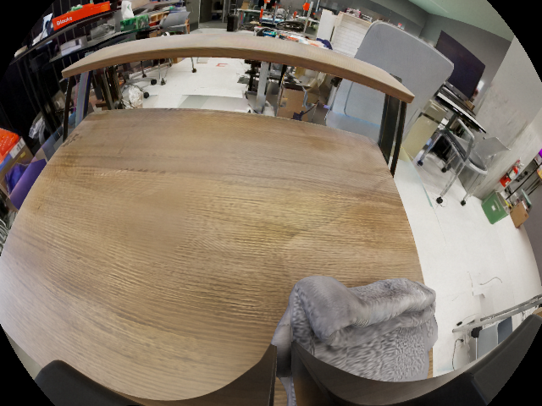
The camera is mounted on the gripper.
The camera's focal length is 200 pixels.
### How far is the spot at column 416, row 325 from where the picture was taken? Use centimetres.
From the lens, the spot at column 416, row 325 is about 13.2cm away.

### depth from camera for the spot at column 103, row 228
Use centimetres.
Seen from the camera, the spot at column 103, row 228 lies at a depth of 17.7cm.

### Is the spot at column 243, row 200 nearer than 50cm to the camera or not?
Yes

